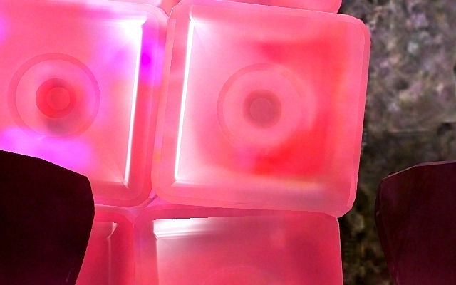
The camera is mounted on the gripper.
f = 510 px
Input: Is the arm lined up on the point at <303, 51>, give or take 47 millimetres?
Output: yes
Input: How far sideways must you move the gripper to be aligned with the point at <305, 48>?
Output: 20 millimetres to the right
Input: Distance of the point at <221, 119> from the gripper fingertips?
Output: 30 millimetres
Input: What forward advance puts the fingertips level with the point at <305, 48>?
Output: 39 millimetres
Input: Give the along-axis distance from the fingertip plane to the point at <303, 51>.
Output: 39 millimetres
